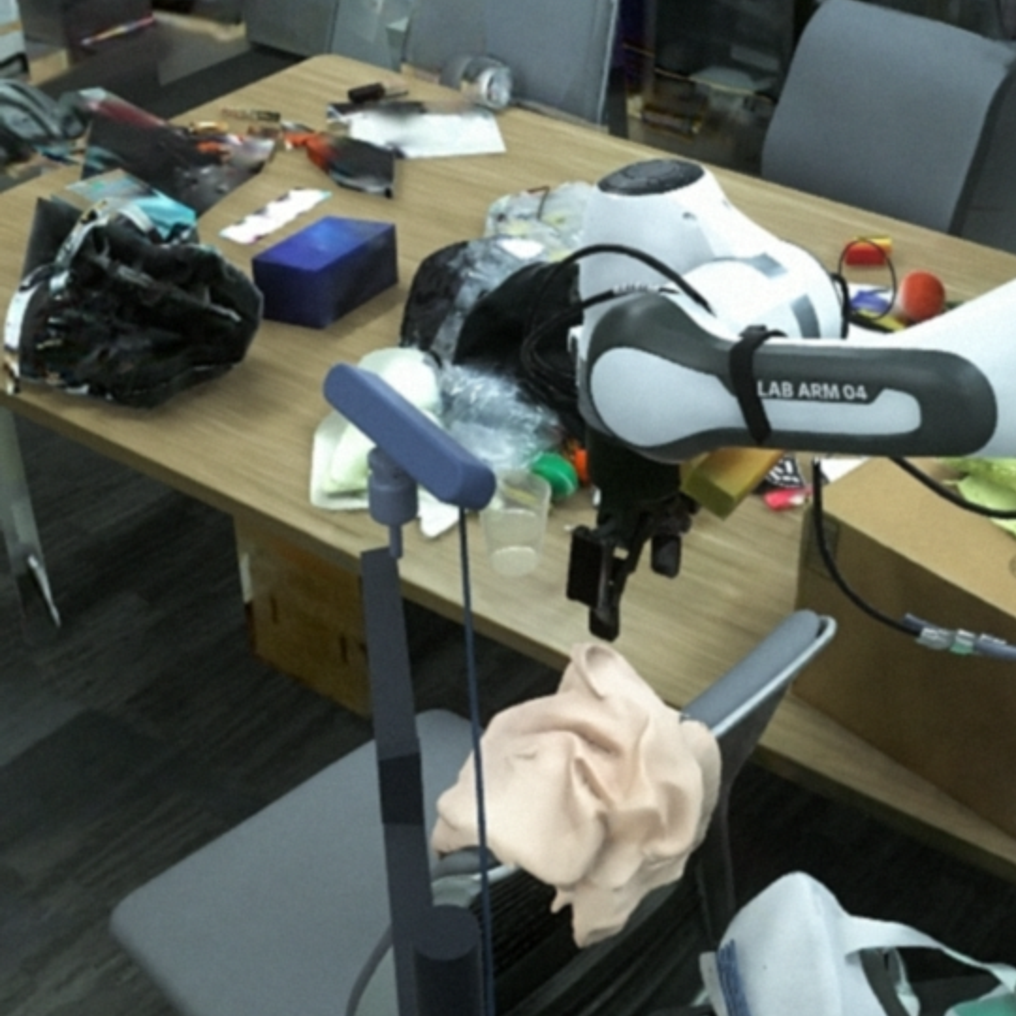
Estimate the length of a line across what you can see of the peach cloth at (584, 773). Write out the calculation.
Real size ≈ 17.6 cm
Edge pixels: (519, 704), (680, 876)
Size in the image = √((680 - 519)² + (876 - 704)²) = 236 px
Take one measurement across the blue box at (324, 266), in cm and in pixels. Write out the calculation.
Real size ≈ 14.2 cm
Edge pixels: (304, 229), (350, 312)
Size in the image = √((350 - 304)² + (312 - 229)²) = 95 px
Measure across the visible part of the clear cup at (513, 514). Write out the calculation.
Real size ≈ 12.7 cm
Edge pixels: (504, 575), (520, 470)
Size in the image = √((520 - 504)² + (575 - 470)²) = 106 px
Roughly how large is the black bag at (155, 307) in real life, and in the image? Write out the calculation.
Real size ≈ 32.4 cm
Edge pixels: (17, 290), (261, 320)
Size in the image = √((261 - 17)² + (320 - 290)²) = 246 px
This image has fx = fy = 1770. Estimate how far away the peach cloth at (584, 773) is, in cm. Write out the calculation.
Distance = focal length · real size / size in the image = 1770 · 17.6 / 236 = 132.0 cm
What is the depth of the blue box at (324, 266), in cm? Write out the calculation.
Distance = focal length · real size / size in the image = 1770 · 14.2 / 95 = 264.6 cm
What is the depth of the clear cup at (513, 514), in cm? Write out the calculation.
Distance = focal length · real size / size in the image = 1770 · 12.7 / 106 = 212.1 cm
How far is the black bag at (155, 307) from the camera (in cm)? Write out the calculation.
Distance = focal length · real size / size in the image = 1770 · 32.4 / 246 = 233.1 cm
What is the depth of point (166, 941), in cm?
181.6
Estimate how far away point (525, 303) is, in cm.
243.6
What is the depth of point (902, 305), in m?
2.629
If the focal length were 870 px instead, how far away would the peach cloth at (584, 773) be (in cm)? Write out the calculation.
Distance = focal length · real size / size in the image = 870 · 17.6 / 236 = 64.9 cm
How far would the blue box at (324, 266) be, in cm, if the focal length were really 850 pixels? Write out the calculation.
Distance = focal length · real size / size in the image = 850 · 14.2 / 95 = 127.1 cm
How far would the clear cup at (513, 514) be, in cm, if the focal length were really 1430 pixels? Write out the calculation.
Distance = focal length · real size / size in the image = 1430 · 12.7 / 106 = 171.3 cm
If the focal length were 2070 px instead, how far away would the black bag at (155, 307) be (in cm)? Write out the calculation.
Distance = focal length · real size / size in the image = 2070 · 32.4 / 246 = 272.6 cm
